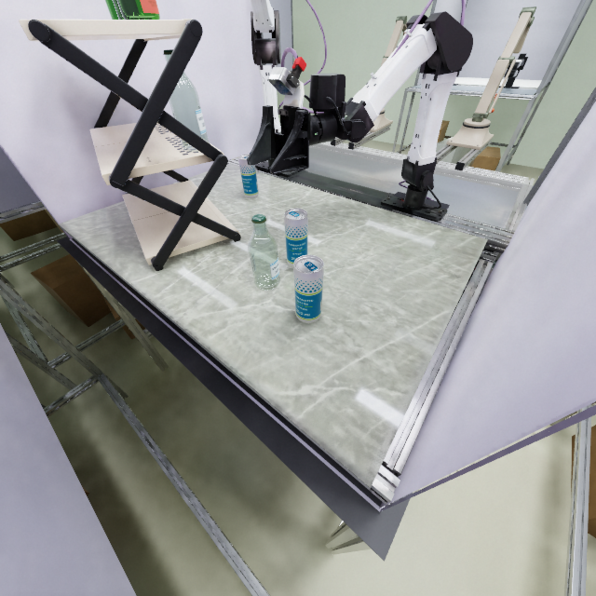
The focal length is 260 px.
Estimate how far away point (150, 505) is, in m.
1.061
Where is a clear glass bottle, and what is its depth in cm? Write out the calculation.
Position in the image: (265, 280)
Opposite edges: (250, 262), (278, 259)
Apparent span = √((278 - 250)² + (262 - 259)²) = 28 px
Physical span ≈ 5.8 cm
Depth = focal length × physical span / apparent span = 260 × 5.8 / 28 = 53.9 cm
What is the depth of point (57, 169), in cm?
80.8
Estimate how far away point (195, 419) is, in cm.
129.9
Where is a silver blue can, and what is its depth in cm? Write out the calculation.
Position in the image: (312, 306)
Opposite edges: (308, 255), (308, 323)
Apparent span = 323 - 255 = 68 px
Physical span ≈ 13.5 cm
Depth = focal length × physical span / apparent span = 260 × 13.5 / 68 = 51.6 cm
